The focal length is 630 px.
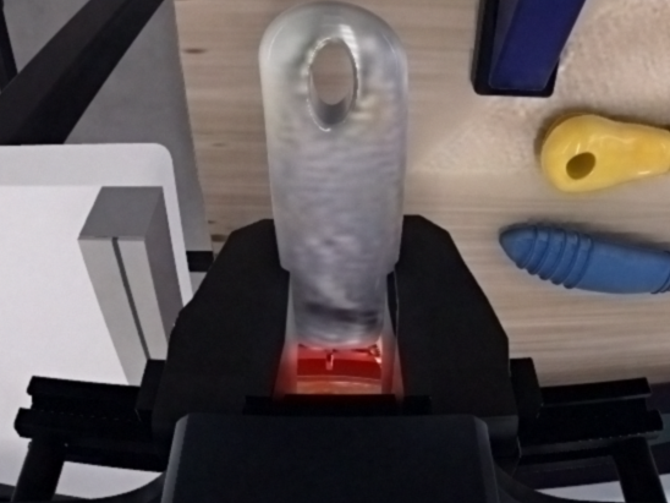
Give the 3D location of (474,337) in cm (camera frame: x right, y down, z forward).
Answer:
(2.0, 1.3, 9.0)

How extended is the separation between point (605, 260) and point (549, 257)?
0.02 m

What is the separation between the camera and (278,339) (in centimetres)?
9.2

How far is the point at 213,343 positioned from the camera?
9.1cm

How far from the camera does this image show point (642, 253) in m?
0.22

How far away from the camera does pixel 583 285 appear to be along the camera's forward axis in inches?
8.97

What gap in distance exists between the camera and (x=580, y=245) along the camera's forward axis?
218 millimetres

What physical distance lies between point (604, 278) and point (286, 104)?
0.18 m

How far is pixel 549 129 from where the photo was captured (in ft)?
0.64

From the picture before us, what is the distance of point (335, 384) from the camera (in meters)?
0.14

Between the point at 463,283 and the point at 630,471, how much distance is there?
0.132 ft

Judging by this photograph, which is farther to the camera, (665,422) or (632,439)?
(665,422)

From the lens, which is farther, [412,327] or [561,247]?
[561,247]

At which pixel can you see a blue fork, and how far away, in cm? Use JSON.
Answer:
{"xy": [626, 275], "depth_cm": 22.3}

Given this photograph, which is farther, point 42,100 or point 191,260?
point 191,260

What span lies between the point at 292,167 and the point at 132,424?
0.150 feet

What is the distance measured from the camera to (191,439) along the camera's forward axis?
0.05m

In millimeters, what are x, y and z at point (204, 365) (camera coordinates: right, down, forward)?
(-18, 16, 88)
